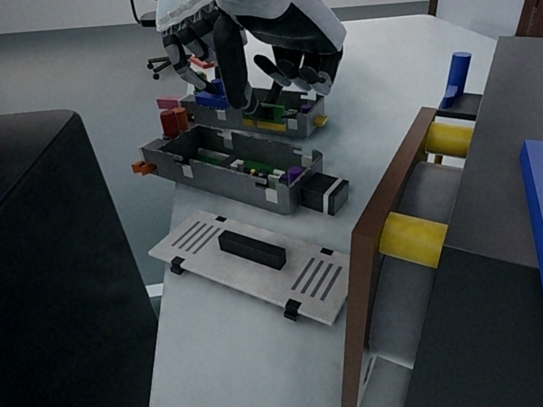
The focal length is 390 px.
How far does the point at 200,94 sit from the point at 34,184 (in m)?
0.217

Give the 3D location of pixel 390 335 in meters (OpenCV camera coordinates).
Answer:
(0.050, 0.055, 0.161)

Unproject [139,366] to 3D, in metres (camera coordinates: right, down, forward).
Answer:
(-0.241, 0.300, 0.728)

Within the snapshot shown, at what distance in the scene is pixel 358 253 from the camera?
0.132 meters

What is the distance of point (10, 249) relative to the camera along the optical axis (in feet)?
1.321

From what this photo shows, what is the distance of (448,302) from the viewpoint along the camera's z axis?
0.130 m

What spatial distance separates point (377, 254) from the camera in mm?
137

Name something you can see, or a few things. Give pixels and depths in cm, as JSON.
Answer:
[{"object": "green circuit board card", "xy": [272, 124], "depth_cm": 37.7}, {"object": "cover", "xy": [296, 290], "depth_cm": 25.9}, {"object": "brown square plate", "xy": [357, 355], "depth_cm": 16.4}]

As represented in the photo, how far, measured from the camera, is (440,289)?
0.421ft

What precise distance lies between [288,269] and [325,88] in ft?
0.522

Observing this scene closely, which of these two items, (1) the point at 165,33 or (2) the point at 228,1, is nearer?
(2) the point at 228,1

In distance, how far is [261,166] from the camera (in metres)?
0.408

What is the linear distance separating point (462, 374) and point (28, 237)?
444 millimetres

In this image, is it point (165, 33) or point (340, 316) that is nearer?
point (340, 316)

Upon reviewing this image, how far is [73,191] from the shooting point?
549 mm

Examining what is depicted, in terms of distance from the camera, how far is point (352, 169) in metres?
0.397

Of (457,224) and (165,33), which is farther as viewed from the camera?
(165,33)

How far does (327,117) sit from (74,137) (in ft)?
1.186
